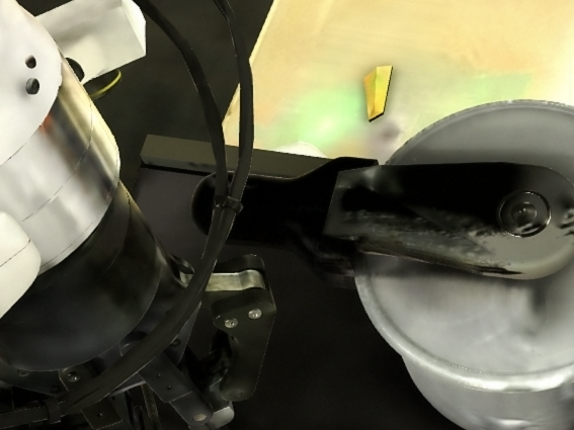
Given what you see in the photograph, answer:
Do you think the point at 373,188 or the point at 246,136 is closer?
the point at 246,136

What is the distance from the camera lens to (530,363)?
56.2 cm

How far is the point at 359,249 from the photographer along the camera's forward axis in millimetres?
601

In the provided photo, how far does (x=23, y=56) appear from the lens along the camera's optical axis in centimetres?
45.8

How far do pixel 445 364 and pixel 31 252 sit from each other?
0.581 feet

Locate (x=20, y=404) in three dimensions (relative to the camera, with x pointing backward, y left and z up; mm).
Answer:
(-606, 107, -76)

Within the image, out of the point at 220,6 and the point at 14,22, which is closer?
the point at 14,22

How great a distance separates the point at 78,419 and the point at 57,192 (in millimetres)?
166

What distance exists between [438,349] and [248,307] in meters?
0.076

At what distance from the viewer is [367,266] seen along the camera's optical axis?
0.600 metres

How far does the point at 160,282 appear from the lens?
21.53 inches

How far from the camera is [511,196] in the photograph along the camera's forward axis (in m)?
0.580

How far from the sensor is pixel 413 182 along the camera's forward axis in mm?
593

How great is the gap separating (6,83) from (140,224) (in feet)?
0.324

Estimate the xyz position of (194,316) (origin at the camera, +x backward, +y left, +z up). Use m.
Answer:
(-0.565, 0.035, -0.038)

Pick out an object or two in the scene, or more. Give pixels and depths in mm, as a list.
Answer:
- yellow block (377, 87): 1396 mm

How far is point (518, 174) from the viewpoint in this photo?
58.4 cm

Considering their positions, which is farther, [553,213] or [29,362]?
[553,213]
